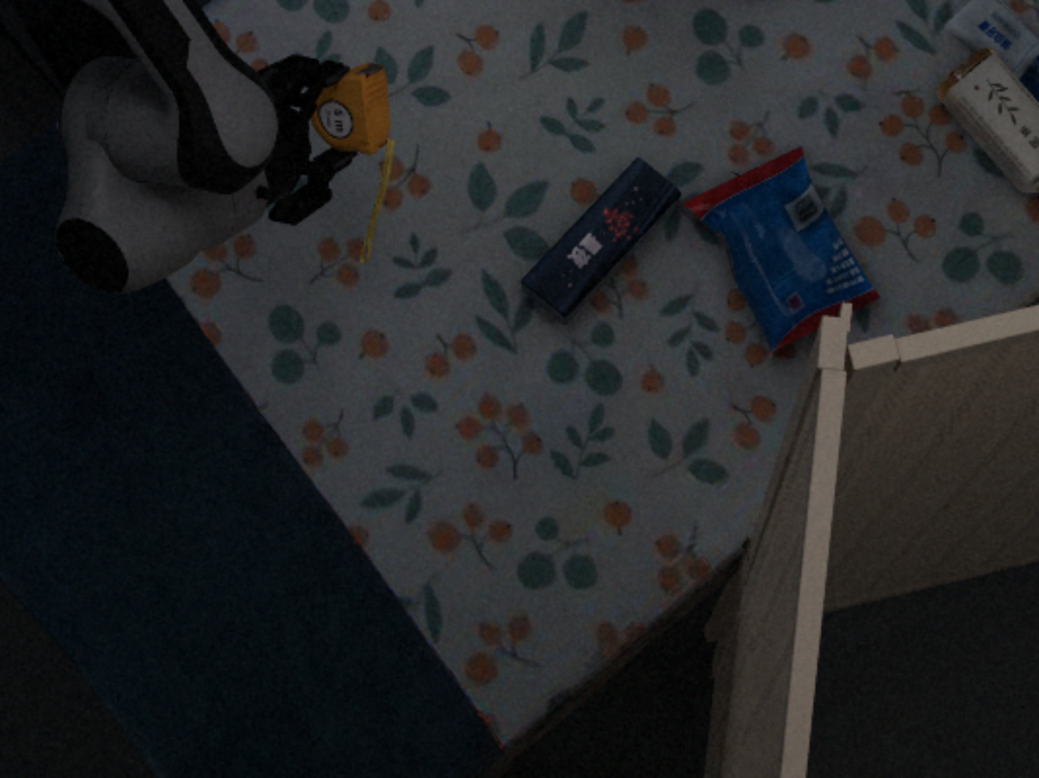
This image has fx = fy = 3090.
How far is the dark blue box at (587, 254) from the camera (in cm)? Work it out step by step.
Physical size ≈ 16.3 cm
Edges: (541, 305), (662, 175)
Size in pixels = sqrt((662 - 541)^2 + (305 - 175)^2) = 178 px
Depth = focal length * physical size / size in pixels = 3090 * 16.3 / 178 = 283.0 cm
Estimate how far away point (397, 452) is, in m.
2.824
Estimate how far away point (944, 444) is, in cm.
233.0
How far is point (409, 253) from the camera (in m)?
2.860
